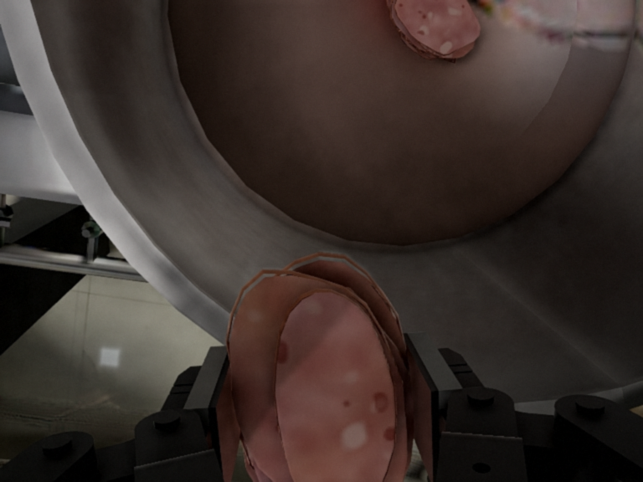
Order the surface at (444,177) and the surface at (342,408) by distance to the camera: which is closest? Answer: The surface at (342,408)
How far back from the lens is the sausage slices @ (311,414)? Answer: Roughly 13.3 cm
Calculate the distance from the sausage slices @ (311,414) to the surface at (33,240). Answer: Roughly 91.9 cm
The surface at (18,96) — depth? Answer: Roughly 48.7 cm
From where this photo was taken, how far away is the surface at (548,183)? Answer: Roughly 44.8 cm
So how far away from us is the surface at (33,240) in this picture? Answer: Roughly 93.1 cm
